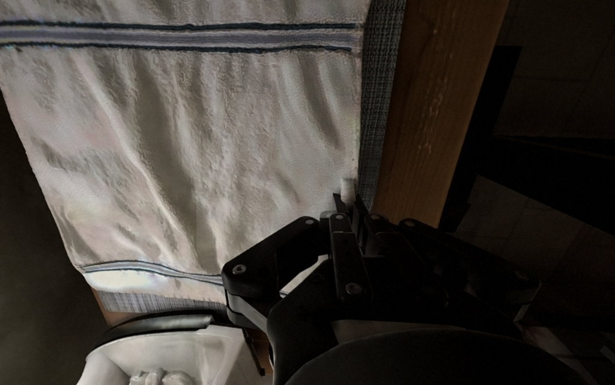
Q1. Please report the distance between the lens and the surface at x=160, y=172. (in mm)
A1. 197

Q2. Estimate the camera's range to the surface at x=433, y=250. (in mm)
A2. 117

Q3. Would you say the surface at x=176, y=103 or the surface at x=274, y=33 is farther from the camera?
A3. surface at x=176, y=103

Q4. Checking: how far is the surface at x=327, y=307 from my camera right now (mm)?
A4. 73

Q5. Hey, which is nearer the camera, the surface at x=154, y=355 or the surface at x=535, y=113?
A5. surface at x=154, y=355

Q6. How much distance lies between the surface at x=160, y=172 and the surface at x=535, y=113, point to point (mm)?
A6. 1087

